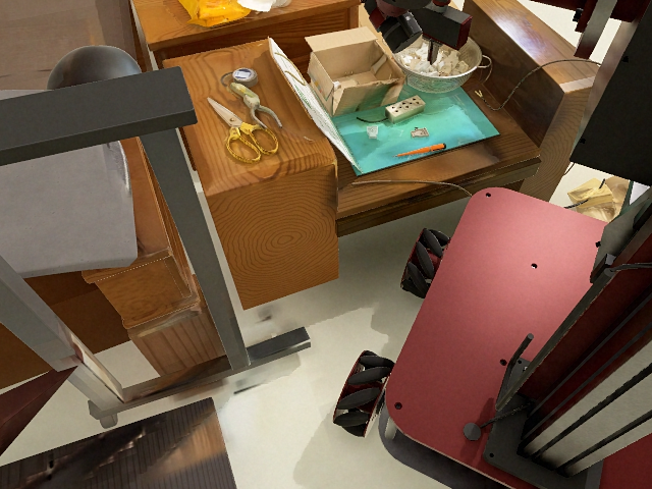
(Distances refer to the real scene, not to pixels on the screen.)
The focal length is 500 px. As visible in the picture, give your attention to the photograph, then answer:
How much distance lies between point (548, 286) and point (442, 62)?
736 mm

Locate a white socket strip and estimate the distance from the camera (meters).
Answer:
(414,108), 1.296 meters

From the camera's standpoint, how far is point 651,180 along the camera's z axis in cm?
53.7

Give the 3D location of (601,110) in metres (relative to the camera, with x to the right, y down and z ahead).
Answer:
(0.284, -0.138, 0.505)

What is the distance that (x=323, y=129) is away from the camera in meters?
1.044

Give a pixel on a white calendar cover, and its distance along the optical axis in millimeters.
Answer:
[310,105], 1084 millimeters

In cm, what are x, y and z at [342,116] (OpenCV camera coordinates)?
(4.6, -33.9, 132.3)

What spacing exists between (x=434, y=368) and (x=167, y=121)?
23.73 inches

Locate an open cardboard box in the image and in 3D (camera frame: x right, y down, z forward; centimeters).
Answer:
(355, 53), at (8.0, -52.3, 136.4)

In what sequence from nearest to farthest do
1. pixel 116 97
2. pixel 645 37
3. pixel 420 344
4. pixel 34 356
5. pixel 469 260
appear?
1. pixel 645 37
2. pixel 116 97
3. pixel 420 344
4. pixel 469 260
5. pixel 34 356

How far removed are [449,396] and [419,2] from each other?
0.614 metres

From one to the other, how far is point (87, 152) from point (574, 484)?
99.6cm

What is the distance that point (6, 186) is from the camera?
2.911 feet

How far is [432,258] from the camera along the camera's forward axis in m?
1.250

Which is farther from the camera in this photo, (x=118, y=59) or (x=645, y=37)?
(x=118, y=59)

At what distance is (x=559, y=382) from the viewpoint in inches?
26.98

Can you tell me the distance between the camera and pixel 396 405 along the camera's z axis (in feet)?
2.786

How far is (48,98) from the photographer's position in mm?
558

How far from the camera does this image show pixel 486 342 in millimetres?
900

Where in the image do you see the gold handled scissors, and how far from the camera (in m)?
[231, 121], 1.057 m

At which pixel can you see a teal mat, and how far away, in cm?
[439, 118], 130.9 cm
